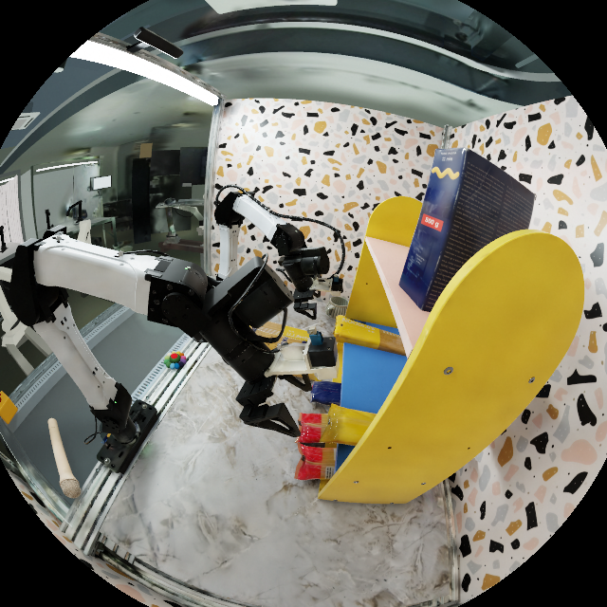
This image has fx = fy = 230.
What's the distance from my viewpoint to the spot at (300, 325)?
Approximately 90.7 cm.
camera to the shelf at (470, 330) distance pls
Approximately 14.7 cm.
Range to the spot at (452, 196)?
Approximately 18.8 cm.
